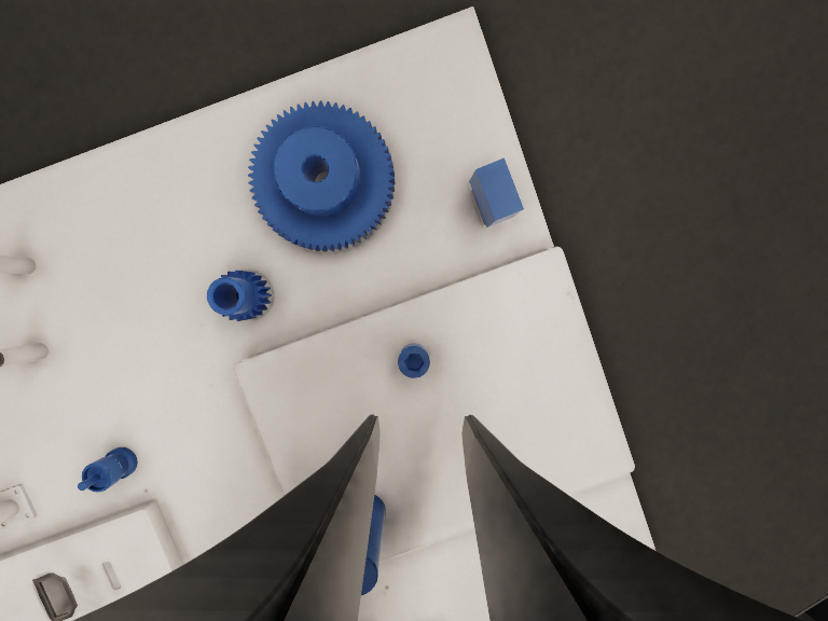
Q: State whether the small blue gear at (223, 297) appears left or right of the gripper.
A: Left
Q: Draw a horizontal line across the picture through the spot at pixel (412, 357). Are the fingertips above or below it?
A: Below
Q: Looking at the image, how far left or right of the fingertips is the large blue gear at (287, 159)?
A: Left 2.1 in
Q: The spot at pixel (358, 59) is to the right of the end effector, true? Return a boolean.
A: False
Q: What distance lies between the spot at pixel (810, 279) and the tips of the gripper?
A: 8.1 in
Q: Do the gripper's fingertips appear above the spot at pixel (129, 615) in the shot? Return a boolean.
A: True
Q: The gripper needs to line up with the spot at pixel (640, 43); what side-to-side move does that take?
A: Right 4.0 in
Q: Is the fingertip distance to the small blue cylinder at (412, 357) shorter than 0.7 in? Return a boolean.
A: False
